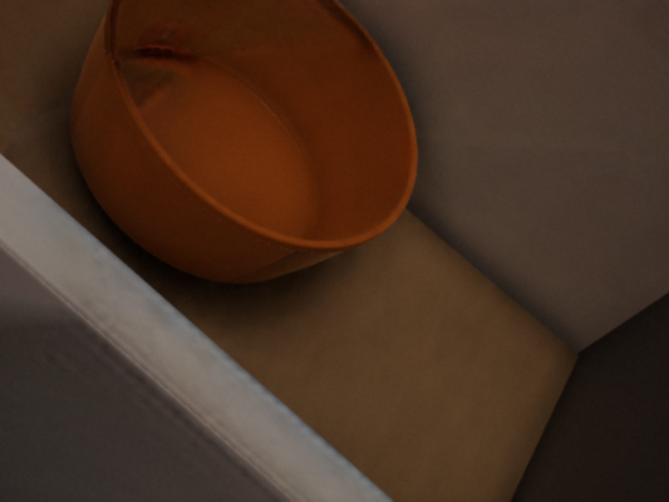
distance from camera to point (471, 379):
37.3 cm
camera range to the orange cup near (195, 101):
36.7 cm
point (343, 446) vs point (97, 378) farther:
point (343, 446)
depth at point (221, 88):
37.4 cm
